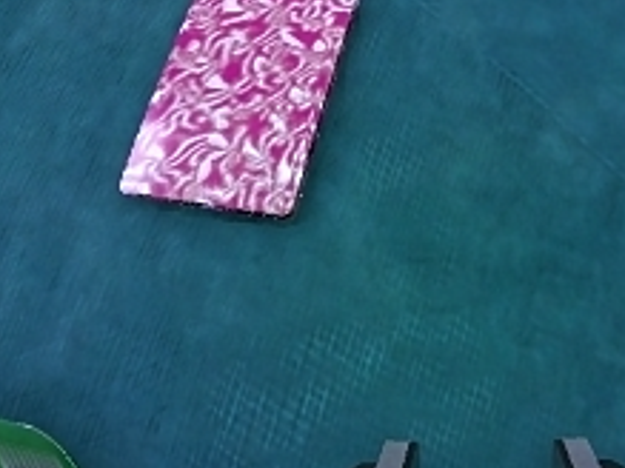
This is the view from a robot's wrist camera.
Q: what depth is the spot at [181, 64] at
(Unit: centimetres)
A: 24.5 centimetres
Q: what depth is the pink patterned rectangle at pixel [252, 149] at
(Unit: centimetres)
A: 22.6 centimetres
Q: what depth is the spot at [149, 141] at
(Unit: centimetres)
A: 23.5 centimetres
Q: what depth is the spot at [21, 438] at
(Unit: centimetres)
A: 18.9 centimetres
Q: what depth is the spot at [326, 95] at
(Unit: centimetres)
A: 23.4 centimetres
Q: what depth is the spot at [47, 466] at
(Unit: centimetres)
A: 18.8 centimetres
